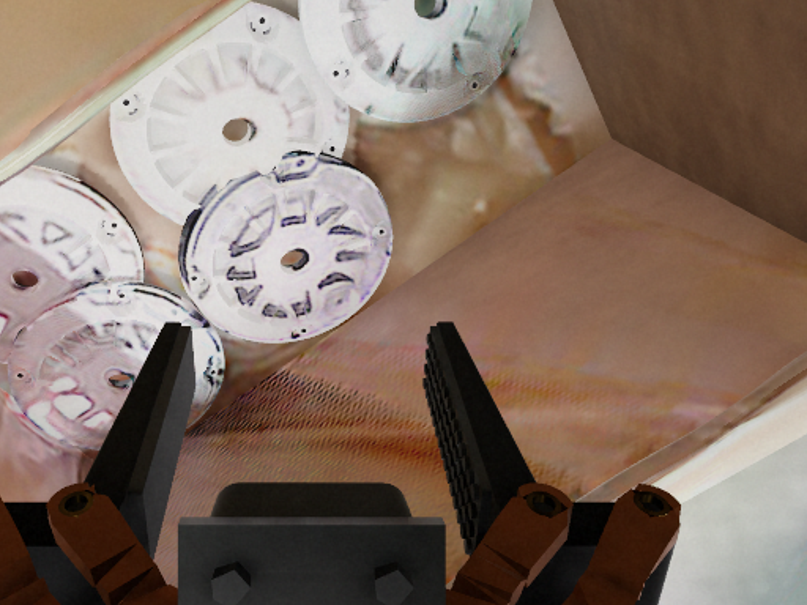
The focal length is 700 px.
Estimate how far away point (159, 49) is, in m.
0.19
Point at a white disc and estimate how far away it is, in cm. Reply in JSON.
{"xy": [248, 238], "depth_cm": 43.2}
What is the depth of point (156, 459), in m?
0.15
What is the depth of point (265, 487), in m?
0.09
